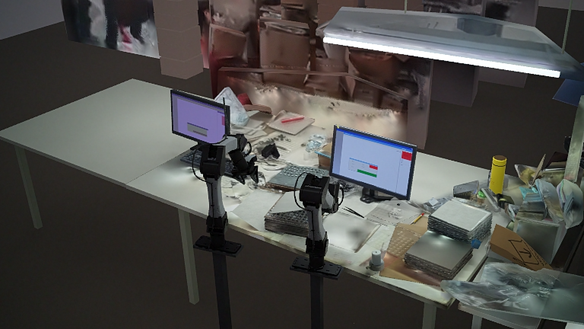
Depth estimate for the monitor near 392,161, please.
About 306 cm

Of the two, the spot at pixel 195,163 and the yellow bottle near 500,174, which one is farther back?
The spot at pixel 195,163

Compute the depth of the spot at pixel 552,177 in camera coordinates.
About 294 cm

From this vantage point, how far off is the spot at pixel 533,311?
About 240 cm

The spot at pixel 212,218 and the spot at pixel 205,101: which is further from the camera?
The spot at pixel 205,101

